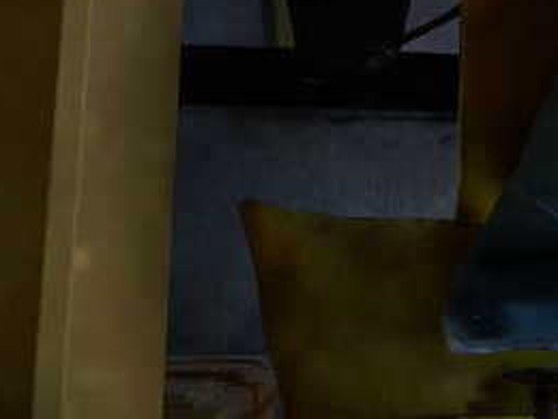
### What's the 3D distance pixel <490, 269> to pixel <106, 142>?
16.7 cm

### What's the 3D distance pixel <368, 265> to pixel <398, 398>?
8.0 cm

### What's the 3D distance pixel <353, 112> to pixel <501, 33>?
70.4 cm

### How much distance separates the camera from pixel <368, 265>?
43.0 cm

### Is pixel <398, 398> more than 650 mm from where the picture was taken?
no

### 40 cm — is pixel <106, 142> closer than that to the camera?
yes

